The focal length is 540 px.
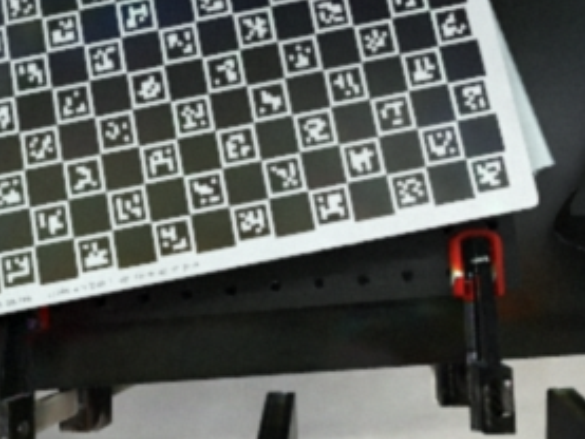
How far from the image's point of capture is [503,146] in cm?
26.7

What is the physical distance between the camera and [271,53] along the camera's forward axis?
28.1 centimetres

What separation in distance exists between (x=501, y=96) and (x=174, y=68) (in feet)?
0.549

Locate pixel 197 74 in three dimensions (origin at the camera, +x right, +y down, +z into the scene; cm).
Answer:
(-4.9, -7.5, 28.2)

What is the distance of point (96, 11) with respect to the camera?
291 mm

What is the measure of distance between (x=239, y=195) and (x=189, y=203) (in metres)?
0.026

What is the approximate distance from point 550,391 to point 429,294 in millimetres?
156

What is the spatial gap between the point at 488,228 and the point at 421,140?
7.9 cm

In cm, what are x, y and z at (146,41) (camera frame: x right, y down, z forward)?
(-7.6, -9.3, 28.7)

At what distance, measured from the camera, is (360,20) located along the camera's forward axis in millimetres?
281

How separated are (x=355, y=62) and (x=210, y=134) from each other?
0.083 m

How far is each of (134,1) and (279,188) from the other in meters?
0.128

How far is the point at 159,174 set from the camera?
27.6 cm

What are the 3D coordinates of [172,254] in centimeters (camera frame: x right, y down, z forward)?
(-6.0, 1.7, 27.0)

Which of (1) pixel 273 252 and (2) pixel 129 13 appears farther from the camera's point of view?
(2) pixel 129 13

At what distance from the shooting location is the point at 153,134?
11.00 inches

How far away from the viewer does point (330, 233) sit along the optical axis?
0.267 m

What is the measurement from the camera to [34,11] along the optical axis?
29.3cm

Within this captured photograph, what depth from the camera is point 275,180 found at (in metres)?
0.272
